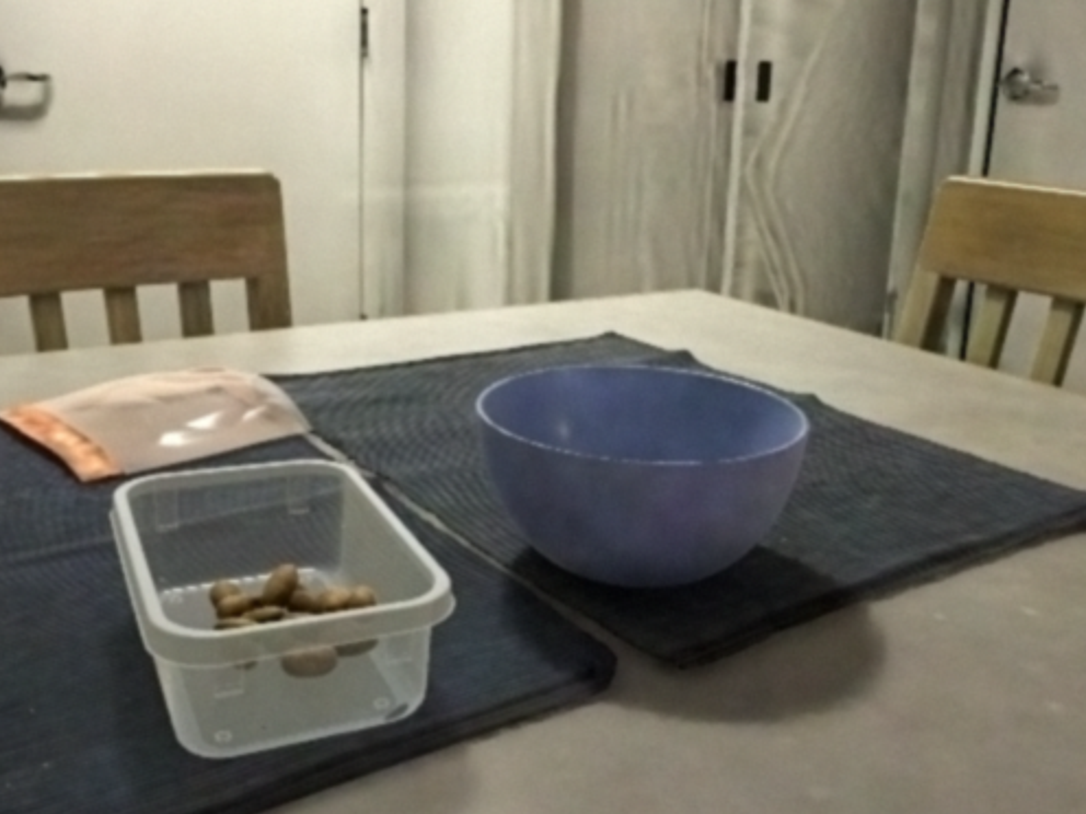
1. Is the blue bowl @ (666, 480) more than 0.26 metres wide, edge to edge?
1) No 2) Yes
1
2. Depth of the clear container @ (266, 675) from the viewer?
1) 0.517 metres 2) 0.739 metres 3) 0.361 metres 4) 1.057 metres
3
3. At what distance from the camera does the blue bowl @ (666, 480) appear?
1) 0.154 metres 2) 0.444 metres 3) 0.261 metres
2
